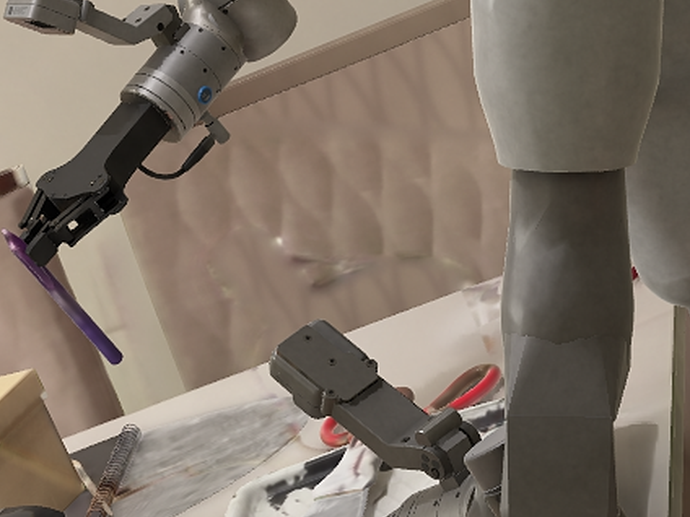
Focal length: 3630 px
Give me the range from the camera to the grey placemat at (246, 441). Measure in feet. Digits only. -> 9.7
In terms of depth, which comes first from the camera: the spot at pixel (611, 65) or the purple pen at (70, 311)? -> spot at pixel (611, 65)
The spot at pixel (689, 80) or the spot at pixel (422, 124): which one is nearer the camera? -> spot at pixel (689, 80)
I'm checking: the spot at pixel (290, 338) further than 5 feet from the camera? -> Yes.
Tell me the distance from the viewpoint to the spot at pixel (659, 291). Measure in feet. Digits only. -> 7.6
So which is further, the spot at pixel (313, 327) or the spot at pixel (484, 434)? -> spot at pixel (484, 434)
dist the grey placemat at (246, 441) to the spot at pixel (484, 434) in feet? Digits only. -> 1.3
